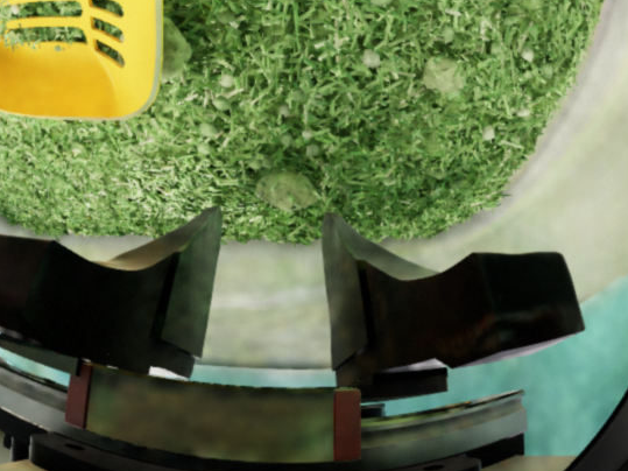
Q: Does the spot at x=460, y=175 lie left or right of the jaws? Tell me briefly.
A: Looks like right.
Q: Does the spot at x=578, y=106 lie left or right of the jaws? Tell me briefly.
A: Looks like right.
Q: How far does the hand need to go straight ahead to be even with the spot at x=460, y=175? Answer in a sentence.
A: I'd say 0.010m.
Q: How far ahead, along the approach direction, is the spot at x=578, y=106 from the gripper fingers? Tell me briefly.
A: Looks like 0.012m.
